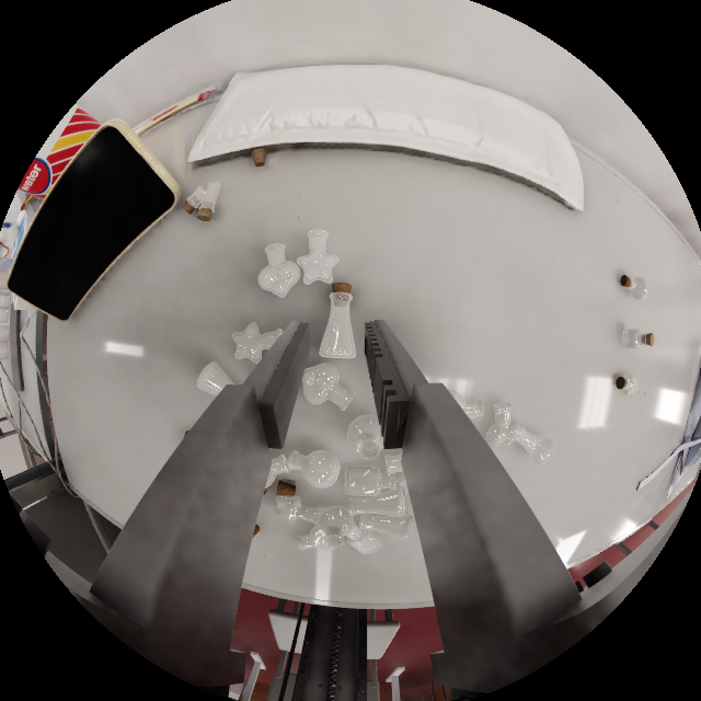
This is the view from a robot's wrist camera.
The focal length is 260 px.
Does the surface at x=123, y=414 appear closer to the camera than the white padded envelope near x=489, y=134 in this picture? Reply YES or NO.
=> NO
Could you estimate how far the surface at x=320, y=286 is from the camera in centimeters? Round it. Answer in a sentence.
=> It's 12 cm away.
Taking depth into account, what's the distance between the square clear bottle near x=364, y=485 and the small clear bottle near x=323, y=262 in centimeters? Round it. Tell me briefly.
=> Estimated: 11 cm.
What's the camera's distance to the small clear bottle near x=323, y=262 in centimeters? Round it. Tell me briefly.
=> 11 cm.
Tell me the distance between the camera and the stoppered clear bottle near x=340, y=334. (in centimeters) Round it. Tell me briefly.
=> Looks like 10 cm.
